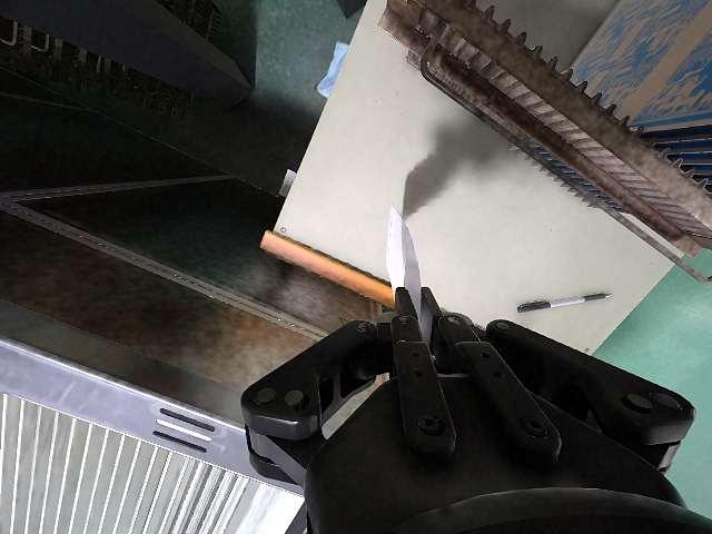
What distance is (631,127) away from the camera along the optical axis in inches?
8.95

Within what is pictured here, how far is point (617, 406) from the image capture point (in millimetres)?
80

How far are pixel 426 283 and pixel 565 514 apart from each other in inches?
18.94

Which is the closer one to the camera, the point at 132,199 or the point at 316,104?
the point at 132,199

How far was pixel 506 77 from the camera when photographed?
248 millimetres

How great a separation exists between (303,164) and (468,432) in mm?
433

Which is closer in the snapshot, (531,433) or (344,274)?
(531,433)

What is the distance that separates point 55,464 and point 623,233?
80.7cm

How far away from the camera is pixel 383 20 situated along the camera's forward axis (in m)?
0.263

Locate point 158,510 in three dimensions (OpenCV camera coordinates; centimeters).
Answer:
(-23.5, 28.9, 34.8)

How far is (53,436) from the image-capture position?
0.293m

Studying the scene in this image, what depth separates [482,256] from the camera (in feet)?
1.597

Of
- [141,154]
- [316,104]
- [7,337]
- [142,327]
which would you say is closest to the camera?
[7,337]

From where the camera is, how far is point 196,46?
30.80 inches

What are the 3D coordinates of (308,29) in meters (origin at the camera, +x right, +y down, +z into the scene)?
(-0.171, -0.860, 1.059)

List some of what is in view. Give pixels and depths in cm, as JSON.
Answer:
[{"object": "white paper sheet", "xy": [403, 248], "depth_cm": 21.3}, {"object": "orange side rail", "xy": [340, 276], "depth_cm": 48.7}, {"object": "pen", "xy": [535, 307], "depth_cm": 50.3}, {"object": "rusty metal rack", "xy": [515, 71], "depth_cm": 20.8}]

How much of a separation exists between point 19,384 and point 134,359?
0.293 ft

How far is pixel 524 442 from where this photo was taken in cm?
6.7
